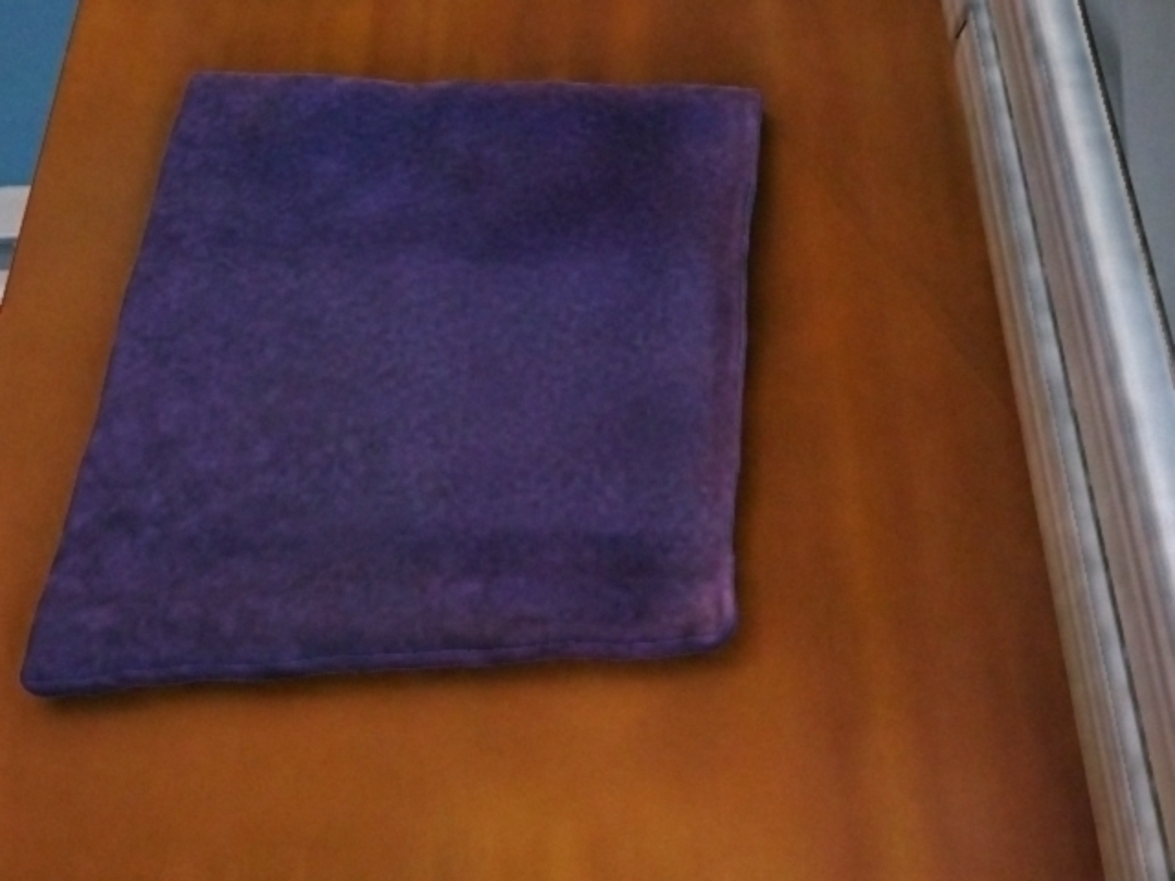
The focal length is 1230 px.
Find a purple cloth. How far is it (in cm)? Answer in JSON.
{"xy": [329, 395], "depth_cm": 19.3}
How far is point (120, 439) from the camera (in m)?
0.19
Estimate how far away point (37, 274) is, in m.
0.21
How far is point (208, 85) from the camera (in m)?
0.23
